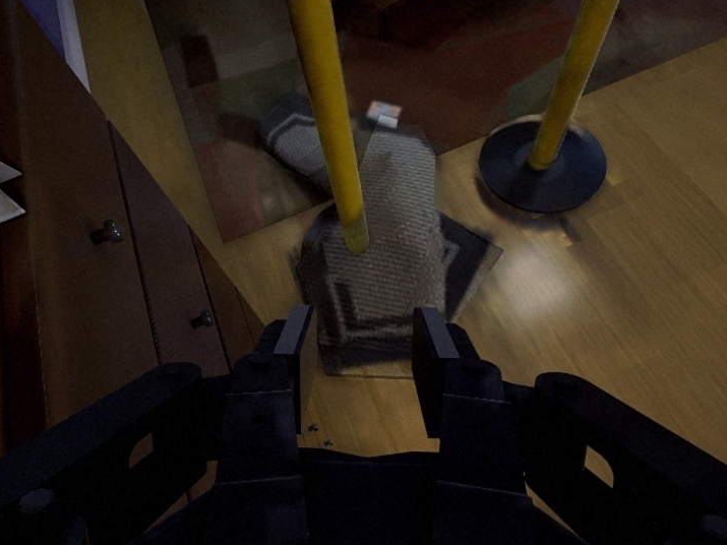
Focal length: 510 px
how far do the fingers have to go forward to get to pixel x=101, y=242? about 14.3cm
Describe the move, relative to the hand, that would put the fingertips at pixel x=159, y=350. left: 13.3cm, then down: 8.2cm, then forward: 16.0cm
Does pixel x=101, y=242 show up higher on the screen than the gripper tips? yes
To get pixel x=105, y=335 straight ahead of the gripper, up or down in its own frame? down
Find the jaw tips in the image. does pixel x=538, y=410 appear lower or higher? lower
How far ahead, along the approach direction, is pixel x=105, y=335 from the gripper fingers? about 9.8cm
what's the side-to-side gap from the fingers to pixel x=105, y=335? left: 13.4cm
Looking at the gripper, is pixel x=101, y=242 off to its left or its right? left
